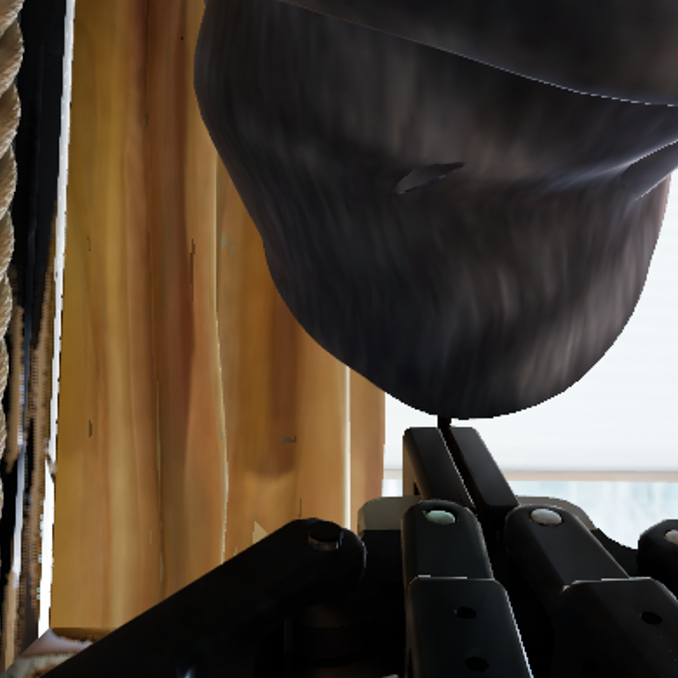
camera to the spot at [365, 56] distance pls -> approx. 0.093 m
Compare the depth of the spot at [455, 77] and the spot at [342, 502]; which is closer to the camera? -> the spot at [455, 77]
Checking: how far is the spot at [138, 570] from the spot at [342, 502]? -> approx. 0.246 m
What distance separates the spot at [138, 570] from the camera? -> approx. 0.892 m
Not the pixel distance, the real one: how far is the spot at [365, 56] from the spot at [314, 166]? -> approx. 0.025 m
